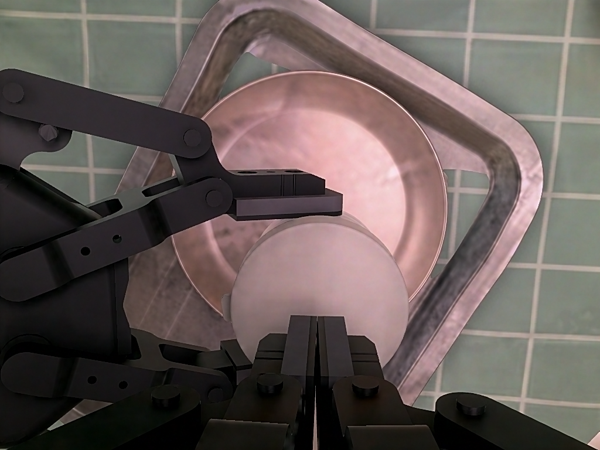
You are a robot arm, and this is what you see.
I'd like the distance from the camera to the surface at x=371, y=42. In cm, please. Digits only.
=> 28.4
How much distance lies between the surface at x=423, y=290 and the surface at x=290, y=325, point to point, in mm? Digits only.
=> 191
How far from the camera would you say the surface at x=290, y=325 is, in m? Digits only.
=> 0.147
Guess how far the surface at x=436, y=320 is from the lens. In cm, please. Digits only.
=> 31.6
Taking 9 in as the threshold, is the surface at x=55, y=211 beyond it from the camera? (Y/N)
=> N.
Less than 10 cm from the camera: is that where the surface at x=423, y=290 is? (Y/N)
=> N.
